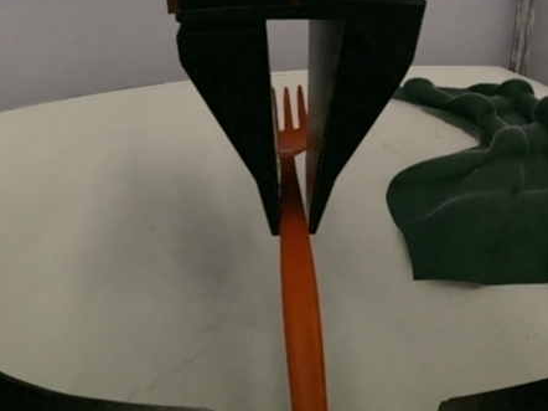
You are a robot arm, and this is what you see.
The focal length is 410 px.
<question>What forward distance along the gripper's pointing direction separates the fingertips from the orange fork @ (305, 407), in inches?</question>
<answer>0.8</answer>
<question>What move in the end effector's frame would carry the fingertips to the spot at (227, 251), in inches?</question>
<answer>1.5 to the left, 0.9 down and 5.8 forward</answer>
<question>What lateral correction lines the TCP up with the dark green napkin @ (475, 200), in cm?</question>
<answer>11.4 to the right</answer>
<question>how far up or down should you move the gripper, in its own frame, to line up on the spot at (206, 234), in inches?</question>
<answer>0.7 down</answer>
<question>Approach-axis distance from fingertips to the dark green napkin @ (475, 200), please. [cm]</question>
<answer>17.0</answer>
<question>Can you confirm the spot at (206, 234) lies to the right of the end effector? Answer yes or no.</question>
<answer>no</answer>
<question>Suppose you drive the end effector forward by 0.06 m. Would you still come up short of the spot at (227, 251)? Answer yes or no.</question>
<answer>yes</answer>
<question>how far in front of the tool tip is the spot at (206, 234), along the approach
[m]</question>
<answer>0.163</answer>
